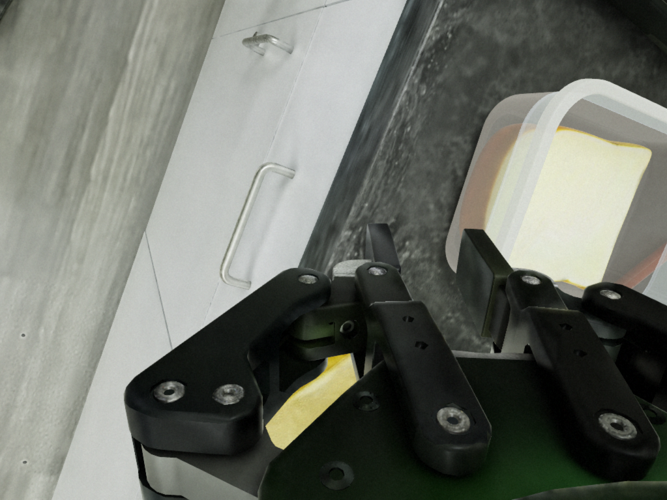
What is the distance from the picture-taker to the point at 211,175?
0.627 m

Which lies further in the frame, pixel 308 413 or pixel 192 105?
pixel 192 105

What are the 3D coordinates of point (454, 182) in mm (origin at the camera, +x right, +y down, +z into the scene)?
(76, -42, 299)

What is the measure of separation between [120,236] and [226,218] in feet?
2.115

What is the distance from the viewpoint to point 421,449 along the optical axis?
72 mm

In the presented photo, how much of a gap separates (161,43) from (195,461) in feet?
3.439

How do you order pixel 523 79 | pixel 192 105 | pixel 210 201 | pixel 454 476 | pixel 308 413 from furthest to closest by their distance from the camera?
1. pixel 192 105
2. pixel 210 201
3. pixel 523 79
4. pixel 308 413
5. pixel 454 476

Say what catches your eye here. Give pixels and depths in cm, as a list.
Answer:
- light grey panel (63,487): 98.3 cm

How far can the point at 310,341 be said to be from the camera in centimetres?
12.6

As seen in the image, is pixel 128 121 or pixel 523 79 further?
pixel 128 121

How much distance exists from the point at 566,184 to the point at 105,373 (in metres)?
0.893

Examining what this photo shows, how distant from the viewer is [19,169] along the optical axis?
941mm

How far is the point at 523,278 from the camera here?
0.128 metres

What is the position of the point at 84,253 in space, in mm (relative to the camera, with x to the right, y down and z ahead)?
(-539, 8, 1039)

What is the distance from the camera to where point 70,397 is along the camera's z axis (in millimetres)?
1130

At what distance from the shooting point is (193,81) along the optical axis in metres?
1.016

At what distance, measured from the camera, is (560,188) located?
12.04 inches

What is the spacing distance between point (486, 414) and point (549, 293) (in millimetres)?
49
